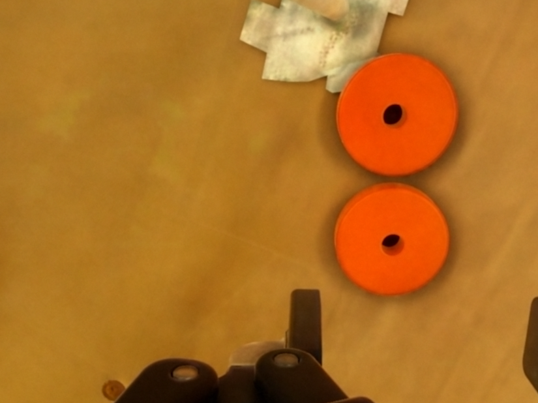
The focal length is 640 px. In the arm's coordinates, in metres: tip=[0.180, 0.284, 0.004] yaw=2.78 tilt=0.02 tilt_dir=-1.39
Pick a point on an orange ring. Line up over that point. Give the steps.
Orange ring: pixel (355, 230)
Going straight down, the gripper lands at: (397, 266)
Offset right in the image ≈ -0.014 m
Offset up in the image ≈ 0.012 m
Image right, in the arm's axes = (cos(yaw), sin(yaw)) = (cos(2.78), sin(2.78)) = (-0.935, 0.354)
Image up, in the arm's axes = (-sin(yaw), cos(yaw)) = (-0.354, -0.935)
Move = offset right · image right + offset up · image up = -0.014 · (-0.935, 0.354) + 0.012 · (-0.354, -0.935) = (0.009, -0.016) m
New position = tip + move = (0.180, 0.284) + (0.009, -0.016) = (0.189, 0.268) m
Length of the move = √(0.009² + (-0.016)²) = 0.018 m
Already lined up (within 0.02 m)? 0.018 < 0.02, so yes
